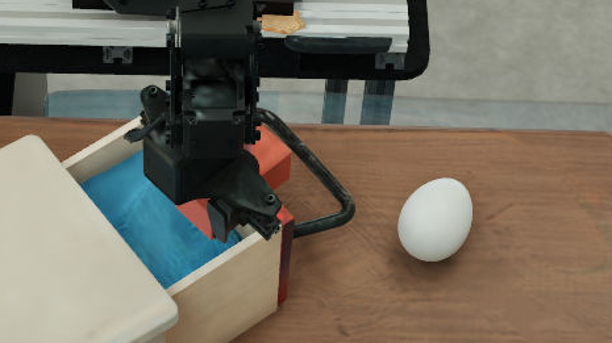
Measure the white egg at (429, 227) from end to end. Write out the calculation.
Physical size ~ 5.3 cm
Edge pixels: (406, 250), (467, 190)
Apparent size = sqrt((467 - 406)**2 + (250 - 190)**2) = 86 px
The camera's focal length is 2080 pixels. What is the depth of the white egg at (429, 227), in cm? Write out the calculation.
Depth = focal length * physical size / apparent size = 2080 * 5.3 / 86 = 128.2 cm
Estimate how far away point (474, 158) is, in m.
1.31
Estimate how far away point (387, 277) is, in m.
1.26
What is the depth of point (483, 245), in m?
1.27
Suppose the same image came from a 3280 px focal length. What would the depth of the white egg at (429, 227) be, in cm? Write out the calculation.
Depth = focal length * physical size / apparent size = 3280 * 5.3 / 86 = 202.1 cm
